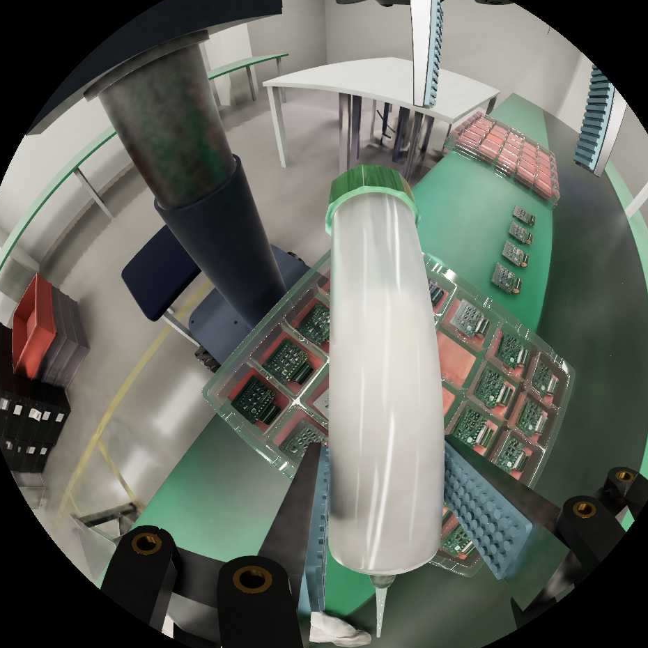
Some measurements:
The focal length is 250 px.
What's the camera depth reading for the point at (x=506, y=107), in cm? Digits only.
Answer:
82.2
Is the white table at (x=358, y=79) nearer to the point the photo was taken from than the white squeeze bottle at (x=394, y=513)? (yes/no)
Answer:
No.
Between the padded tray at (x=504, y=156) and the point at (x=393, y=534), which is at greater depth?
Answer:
padded tray at (x=504, y=156)
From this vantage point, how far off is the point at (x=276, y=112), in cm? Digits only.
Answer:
117.6
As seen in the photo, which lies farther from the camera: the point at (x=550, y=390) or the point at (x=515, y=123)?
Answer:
point at (x=515, y=123)
